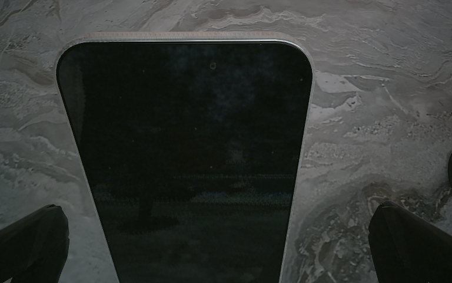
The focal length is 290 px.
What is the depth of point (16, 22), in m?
0.26
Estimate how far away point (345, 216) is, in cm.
18.8
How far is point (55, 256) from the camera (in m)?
0.08
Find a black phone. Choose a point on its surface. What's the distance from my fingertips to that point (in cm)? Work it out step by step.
Where the fingertips would meet: at (219, 220), depth ≈ 8.7 cm
Black phone: at (173, 174), depth ≈ 9.5 cm
Forward = object depth - fingertip depth = 9.5 - 8.7 = 0.8 cm
Right of the fingertips ≈ -1.5 cm
Down from the fingertips ≈ -1.3 cm
Straight-line distance = √(forward² + right² + down²) = √(0.8² + (-1.5)² + (-1.3)²) = 2.1 cm
